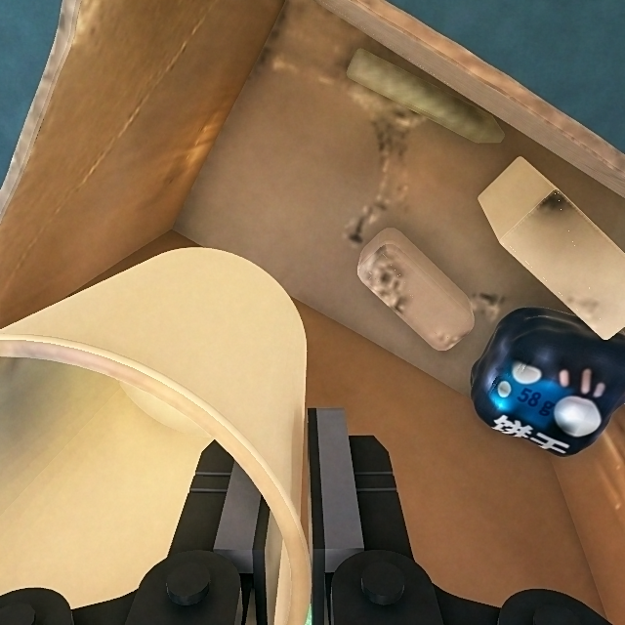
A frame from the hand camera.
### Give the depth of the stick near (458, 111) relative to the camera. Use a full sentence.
The z-distance from the camera to the stick near (458, 111) is 25.7 cm.

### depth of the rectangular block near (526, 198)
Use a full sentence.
The rectangular block near (526, 198) is at a depth of 22.2 cm.

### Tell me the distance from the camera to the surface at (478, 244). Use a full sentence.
The surface at (478, 244) appears at a camera distance of 29.0 cm.

